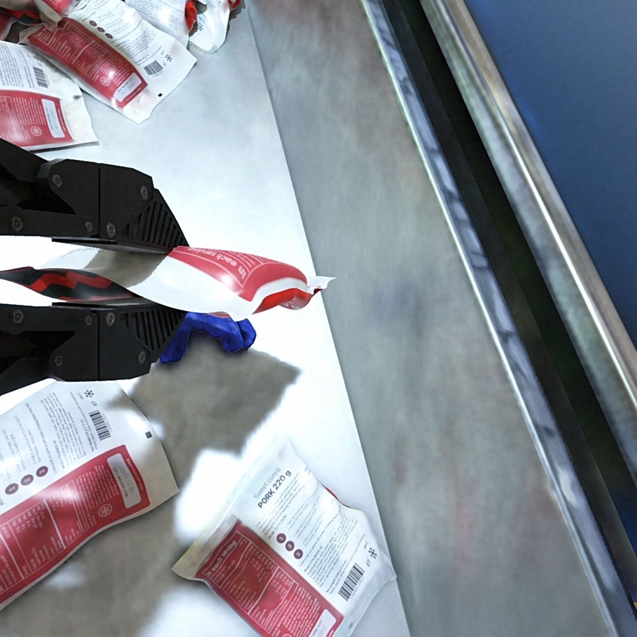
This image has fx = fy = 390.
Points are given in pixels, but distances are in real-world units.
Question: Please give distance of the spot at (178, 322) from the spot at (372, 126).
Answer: 26.5 cm

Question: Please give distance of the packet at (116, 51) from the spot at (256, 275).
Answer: 49.7 cm

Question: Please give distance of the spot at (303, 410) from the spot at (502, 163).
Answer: 30.5 cm

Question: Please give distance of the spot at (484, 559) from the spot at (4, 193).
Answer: 34.3 cm

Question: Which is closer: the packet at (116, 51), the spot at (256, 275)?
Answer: the spot at (256, 275)

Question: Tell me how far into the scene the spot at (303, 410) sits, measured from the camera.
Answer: 43.5 cm

